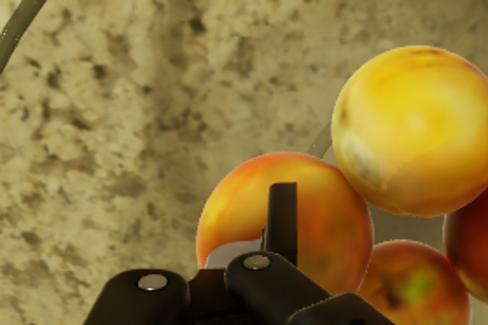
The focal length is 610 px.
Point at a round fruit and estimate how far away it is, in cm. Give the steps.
Location: (429, 105)
Opposite edges: (419, 45), (419, 216)
Size in the image = 216 - 45 = 171 px
Real size ≈ 5.7 cm
Depth = focal length · real size / size in the image = 610 · 5.7 / 171 = 20.3 cm
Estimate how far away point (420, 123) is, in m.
0.187
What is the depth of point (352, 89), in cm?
20.2
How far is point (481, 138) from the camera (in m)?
0.192
